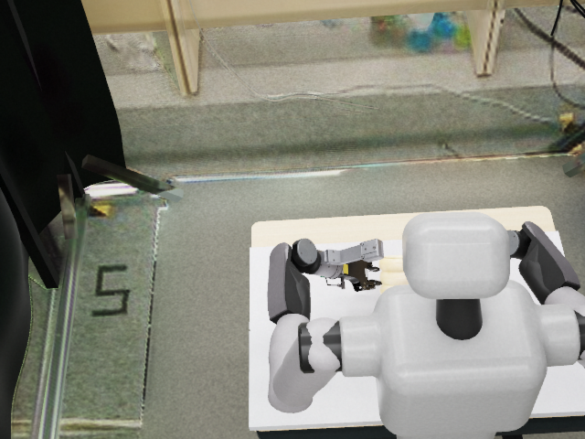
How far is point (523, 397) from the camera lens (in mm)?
1358

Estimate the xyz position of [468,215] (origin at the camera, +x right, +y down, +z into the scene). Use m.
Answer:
(0.259, -0.006, 1.282)

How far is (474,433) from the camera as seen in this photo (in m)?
1.530

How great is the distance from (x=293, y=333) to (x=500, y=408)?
1.600ft

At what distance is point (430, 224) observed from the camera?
124.3cm

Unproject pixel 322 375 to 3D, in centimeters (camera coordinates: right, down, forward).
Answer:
(4.9, 25.6, 143.0)

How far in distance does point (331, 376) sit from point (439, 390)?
200 mm

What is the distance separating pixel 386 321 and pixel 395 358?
7.0 cm

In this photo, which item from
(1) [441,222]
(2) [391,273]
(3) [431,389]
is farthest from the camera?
(2) [391,273]

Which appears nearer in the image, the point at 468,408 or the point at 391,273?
the point at 468,408

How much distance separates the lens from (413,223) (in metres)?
1.284

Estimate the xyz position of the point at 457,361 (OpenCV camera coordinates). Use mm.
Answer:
(253, 218, 1333)

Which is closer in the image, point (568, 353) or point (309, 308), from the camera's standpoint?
point (568, 353)

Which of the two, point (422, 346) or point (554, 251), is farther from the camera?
point (554, 251)

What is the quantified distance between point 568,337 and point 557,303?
0.384m

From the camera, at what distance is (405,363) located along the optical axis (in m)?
1.336

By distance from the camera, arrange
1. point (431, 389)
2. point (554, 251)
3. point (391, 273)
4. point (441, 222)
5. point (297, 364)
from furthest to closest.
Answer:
point (391, 273)
point (554, 251)
point (297, 364)
point (431, 389)
point (441, 222)

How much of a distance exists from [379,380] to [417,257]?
0.872 feet

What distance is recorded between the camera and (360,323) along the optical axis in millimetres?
1406

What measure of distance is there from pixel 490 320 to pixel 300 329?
303 millimetres

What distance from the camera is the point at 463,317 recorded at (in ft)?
4.371

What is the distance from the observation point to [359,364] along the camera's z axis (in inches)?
54.77

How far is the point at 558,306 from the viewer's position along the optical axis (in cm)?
141.3
